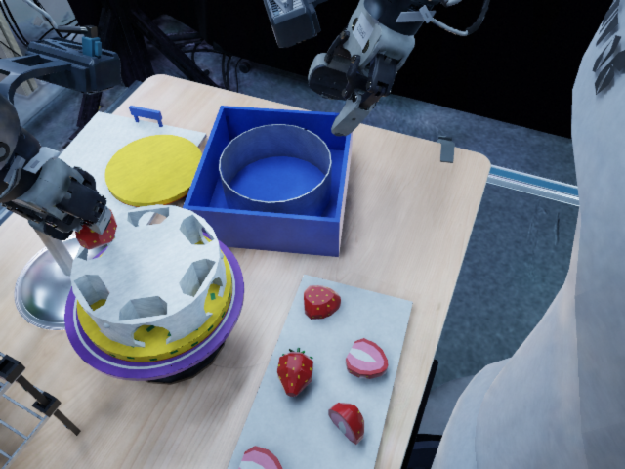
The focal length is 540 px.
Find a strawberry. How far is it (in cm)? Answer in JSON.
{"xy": [367, 365], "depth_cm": 56.4}
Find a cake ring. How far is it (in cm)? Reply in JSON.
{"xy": [270, 137], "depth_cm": 76.8}
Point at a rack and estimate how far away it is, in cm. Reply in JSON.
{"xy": [55, 405], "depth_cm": 49.3}
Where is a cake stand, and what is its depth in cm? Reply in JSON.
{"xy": [201, 356], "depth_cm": 51.3}
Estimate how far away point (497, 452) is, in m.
0.364
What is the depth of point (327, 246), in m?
0.672
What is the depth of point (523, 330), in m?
1.292
